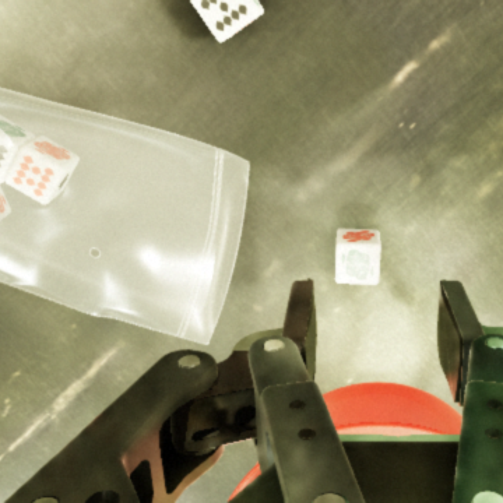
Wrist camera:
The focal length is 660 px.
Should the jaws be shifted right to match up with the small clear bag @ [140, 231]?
No.
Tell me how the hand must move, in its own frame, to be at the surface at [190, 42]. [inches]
Shift 2.4 inches left, 2.9 inches up and 2.1 inches forward.
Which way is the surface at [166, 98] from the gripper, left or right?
Confirmed: left.
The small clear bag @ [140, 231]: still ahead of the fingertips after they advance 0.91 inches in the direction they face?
Yes.
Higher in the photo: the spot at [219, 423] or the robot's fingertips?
In the photo, the robot's fingertips appear higher than the spot at [219, 423].
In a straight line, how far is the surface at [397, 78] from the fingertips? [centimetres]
Estimated at 8.1 centimetres.
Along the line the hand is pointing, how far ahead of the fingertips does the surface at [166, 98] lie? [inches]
The surface at [166, 98]: 2.1 inches.
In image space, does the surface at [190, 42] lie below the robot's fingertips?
No.
